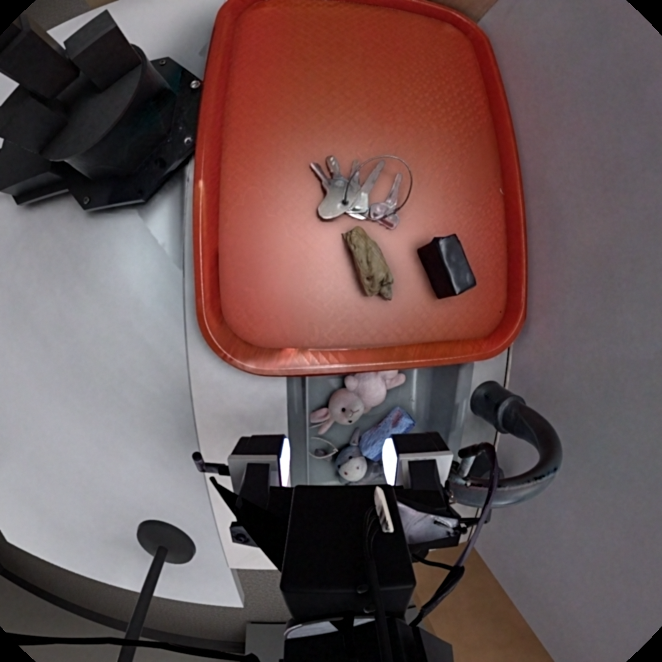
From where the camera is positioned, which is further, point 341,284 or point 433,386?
point 433,386

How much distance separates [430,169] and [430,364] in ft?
0.569

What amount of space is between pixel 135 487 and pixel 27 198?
329 mm

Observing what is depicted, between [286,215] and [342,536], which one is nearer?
[342,536]

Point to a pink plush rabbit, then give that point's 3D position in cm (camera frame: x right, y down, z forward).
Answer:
(375,388), at (4.6, 5.9, 31.1)

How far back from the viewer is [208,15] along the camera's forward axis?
0.606 ft

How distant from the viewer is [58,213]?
20.4 centimetres

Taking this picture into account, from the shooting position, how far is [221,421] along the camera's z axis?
0.258m

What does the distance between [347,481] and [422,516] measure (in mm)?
247

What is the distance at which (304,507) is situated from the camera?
85 millimetres

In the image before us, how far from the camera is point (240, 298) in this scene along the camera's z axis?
0.236m

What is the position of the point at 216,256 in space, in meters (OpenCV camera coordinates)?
(-0.091, -0.059, 0.227)

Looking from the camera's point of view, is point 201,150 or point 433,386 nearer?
point 201,150

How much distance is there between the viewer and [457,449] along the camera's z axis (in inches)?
11.57

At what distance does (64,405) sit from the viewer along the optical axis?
0.236m

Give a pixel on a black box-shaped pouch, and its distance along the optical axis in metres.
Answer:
(457, 271), 0.217 metres

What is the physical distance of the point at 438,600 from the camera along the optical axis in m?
0.071

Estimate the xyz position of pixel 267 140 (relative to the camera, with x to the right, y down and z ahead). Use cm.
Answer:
(-5.3, -15.8, 21.7)

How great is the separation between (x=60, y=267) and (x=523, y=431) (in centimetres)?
45.9
